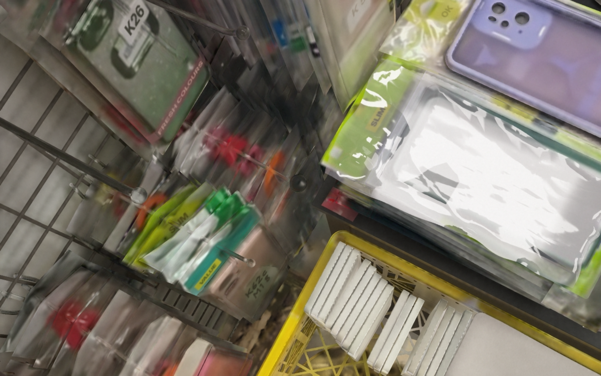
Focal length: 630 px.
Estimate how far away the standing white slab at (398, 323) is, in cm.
57.0
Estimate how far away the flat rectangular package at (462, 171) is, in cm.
46.4
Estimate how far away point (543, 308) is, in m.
0.567
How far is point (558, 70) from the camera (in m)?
0.478
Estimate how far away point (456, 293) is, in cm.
60.1
